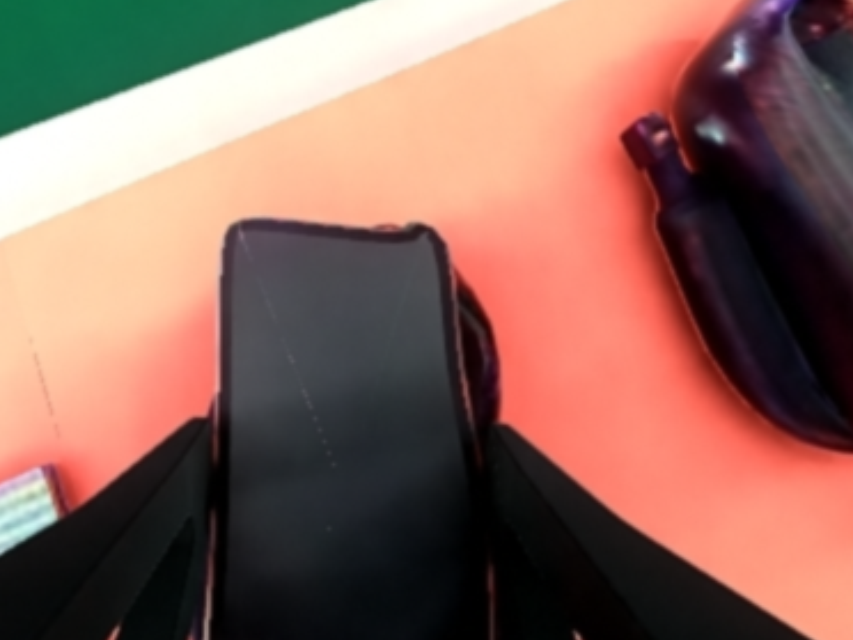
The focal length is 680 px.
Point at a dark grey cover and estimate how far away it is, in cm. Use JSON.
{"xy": [379, 547], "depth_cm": 10.1}
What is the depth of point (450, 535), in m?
0.101
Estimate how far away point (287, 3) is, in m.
0.218
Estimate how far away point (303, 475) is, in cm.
10.4
